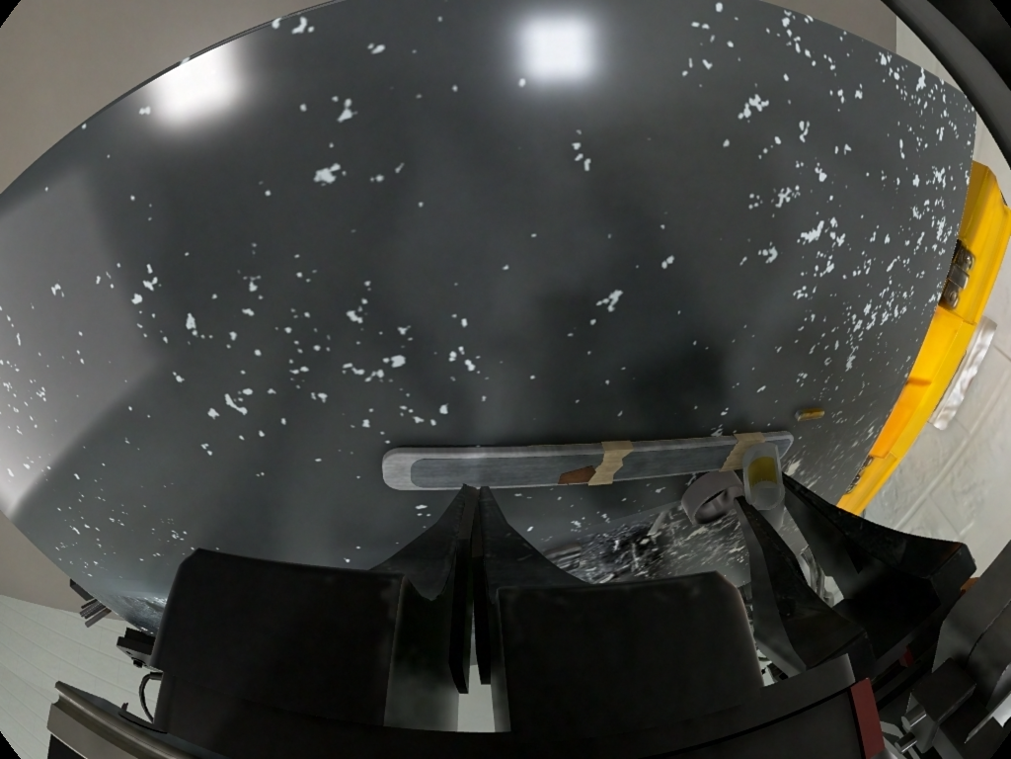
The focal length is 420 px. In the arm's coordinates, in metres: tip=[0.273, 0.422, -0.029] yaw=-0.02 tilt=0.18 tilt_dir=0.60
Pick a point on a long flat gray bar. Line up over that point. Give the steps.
Long flat gray bar: at (595, 461)
Where the gripper would land: (469, 456)
Offset right in the image ~ 0.048 m
Offset up in the image ~ -0.009 m
Image right, in the arm's axes = (cos(yaw), sin(yaw)) = (cos(-0.02), sin(-0.02)) = (1.000, -0.020)
Image up, in the arm's axes = (-sin(yaw), cos(yaw)) = (0.020, 1.000)
Move = offset right * image right + offset up * image up = 0.048 * (1.000, -0.020) + (-0.009) * (0.020, 1.000) = (0.048, -0.010) m
Target = tip + move = (0.273, 0.422) + (0.048, -0.010) = (0.321, 0.412) m
Distance to move = sqrt(0.048**2 + (-0.010)**2) = 0.049 m
Lined up to begin with (within 0.02 m)? 0.049 >= 0.02, so no
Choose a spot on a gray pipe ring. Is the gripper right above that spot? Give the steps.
Gray pipe ring: at (693, 494)
Where the gripper would land: (469, 456)
Offset right in the image ~ 0.109 m
Offset up in the image ~ -0.044 m
Image right, in the arm's axes = (cos(yaw), sin(yaw)) = (cos(-0.02), sin(-0.02)) = (1.000, -0.020)
Image up, in the arm's axes = (-sin(yaw), cos(yaw)) = (0.020, 1.000)
Move = offset right * image right + offset up * image up = 0.109 * (1.000, -0.020) + (-0.044) * (0.020, 1.000) = (0.108, -0.046) m
Target = tip + move = (0.273, 0.422) + (0.108, -0.046) = (0.381, 0.376) m
Distance to move = sqrt(0.108**2 + (-0.046)**2) = 0.117 m
Lined up (within 0.02 m)? 0.117 >= 0.02, so no
